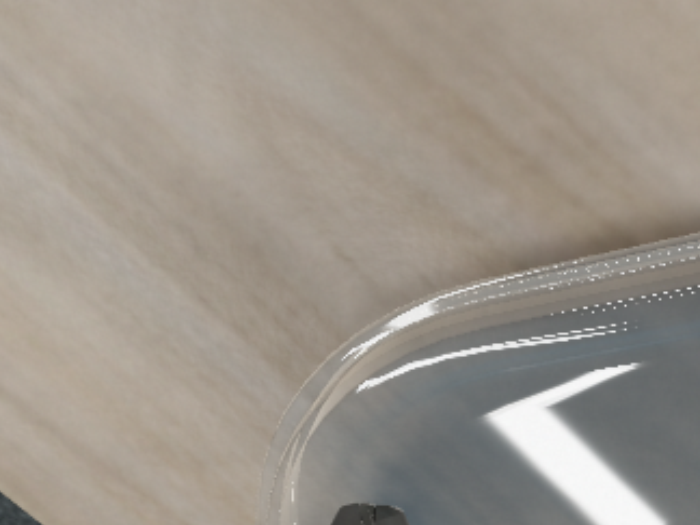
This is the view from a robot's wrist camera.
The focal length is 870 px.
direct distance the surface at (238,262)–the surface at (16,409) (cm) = 3.8
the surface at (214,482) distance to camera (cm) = 10.9
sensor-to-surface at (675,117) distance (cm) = 8.0
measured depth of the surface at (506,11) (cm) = 8.0
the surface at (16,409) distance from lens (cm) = 11.1
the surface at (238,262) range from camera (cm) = 9.6
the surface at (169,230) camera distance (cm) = 9.7
